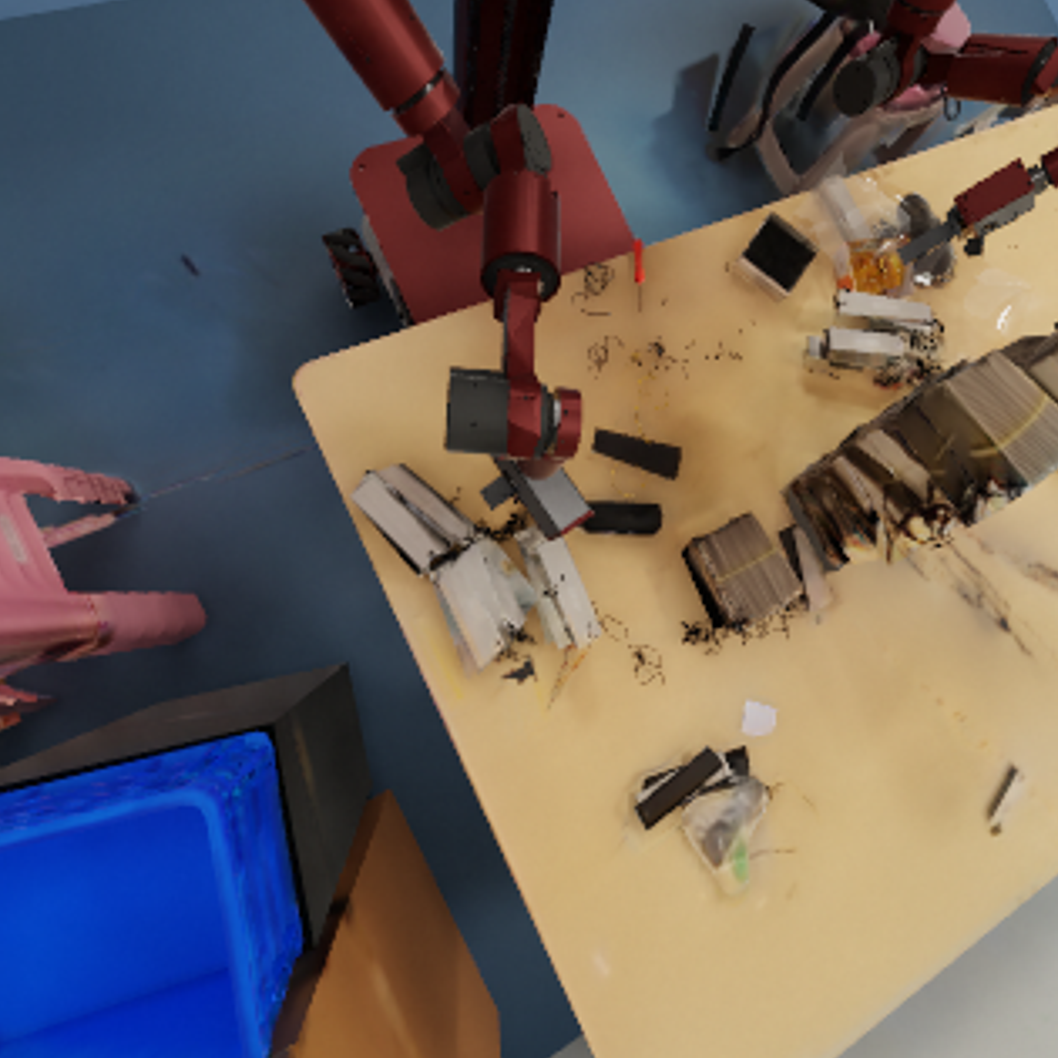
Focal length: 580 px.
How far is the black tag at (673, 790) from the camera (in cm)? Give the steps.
Actual span ~ 12.3 cm
Edge pixels: (640, 819), (715, 756)
Span in pixels = sqrt((715 - 640)**2 + (819 - 756)**2) = 98 px
Depth = focal length * actual span / span in pixels = 580 * 12.3 / 98 = 72.8 cm
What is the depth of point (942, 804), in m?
0.830
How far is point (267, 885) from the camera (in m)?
0.679
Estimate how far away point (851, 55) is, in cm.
142.0
